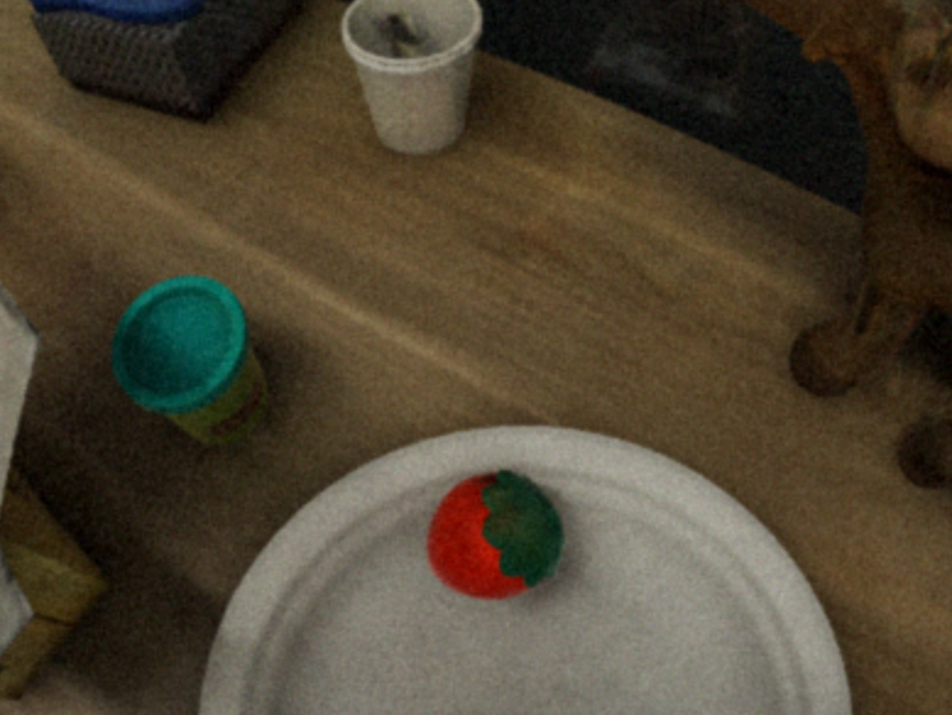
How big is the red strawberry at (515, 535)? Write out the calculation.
Physical span ≈ 4.4 cm
Edges: (426, 535), (564, 535)
Apparent span = 564 - 426 = 138 px
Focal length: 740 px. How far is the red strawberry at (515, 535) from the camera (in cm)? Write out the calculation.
Distance = focal length * physical span / apparent span = 740 * 4.4 / 138 = 23.6 cm
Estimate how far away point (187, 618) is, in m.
0.239
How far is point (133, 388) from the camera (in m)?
0.224
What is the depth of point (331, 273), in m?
0.313
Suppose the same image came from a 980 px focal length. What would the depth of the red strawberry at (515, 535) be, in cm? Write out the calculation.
Distance = focal length * physical span / apparent span = 980 * 4.4 / 138 = 31.2 cm
